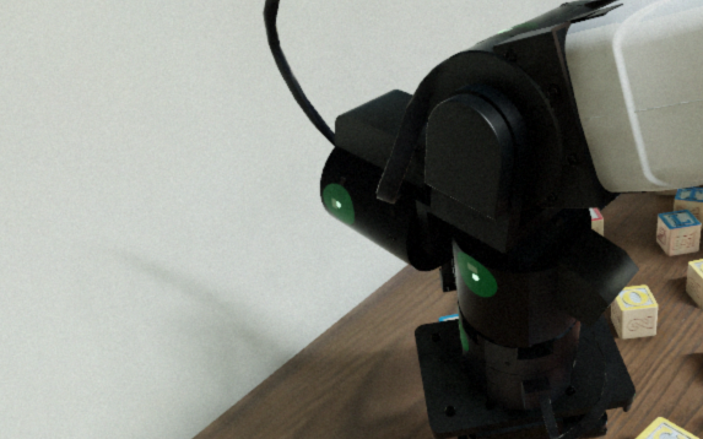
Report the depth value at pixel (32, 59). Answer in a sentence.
The scene depth at pixel (32, 59) is 15.1 in.
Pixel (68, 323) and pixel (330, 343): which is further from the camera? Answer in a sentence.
In terms of distance to the camera, between pixel (68, 323) and pixel (330, 343) the larger belongs to pixel (330, 343).
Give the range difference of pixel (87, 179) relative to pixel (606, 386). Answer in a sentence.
The additional distance from the camera to pixel (87, 179), beyond pixel (606, 386), is 6.3 in.
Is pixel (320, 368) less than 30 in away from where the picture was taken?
yes
